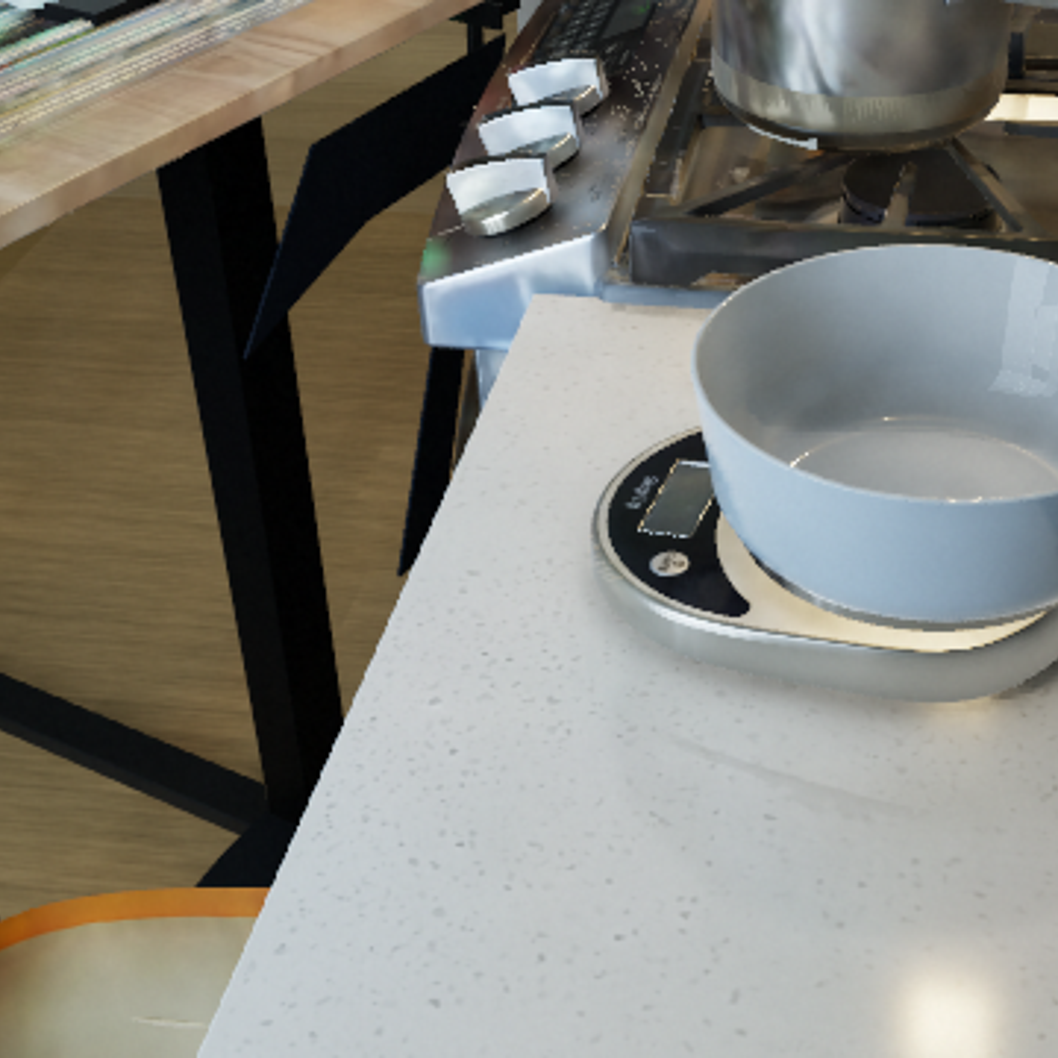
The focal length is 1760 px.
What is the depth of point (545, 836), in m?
0.587
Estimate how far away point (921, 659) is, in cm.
62.2
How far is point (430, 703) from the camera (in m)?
0.641
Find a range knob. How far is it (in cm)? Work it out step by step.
Position in the image: (518, 213)
Edge pixels: (459, 208), (555, 168)
Apparent size = √((555 − 459)² + (208 − 168)²) = 104 px
Physical size ≈ 5.6 cm
Distance from the camera = focal length × physical size / apparent size = 1760 × 5.6 / 104 = 94.8 cm
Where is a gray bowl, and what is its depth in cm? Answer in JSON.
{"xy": [980, 465], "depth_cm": 68.6}
